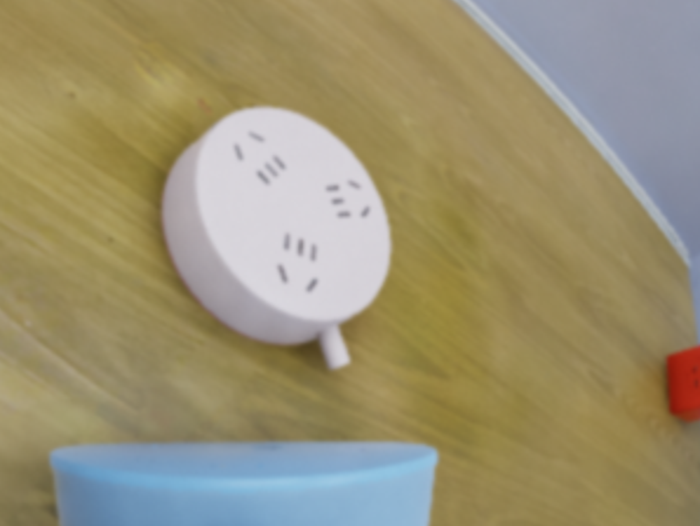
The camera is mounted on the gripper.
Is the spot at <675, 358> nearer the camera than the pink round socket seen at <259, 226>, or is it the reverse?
the pink round socket seen at <259, 226>
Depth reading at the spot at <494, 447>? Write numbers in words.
thirty centimetres
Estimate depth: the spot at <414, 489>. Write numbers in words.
twelve centimetres
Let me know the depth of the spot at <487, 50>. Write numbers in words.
fifty centimetres
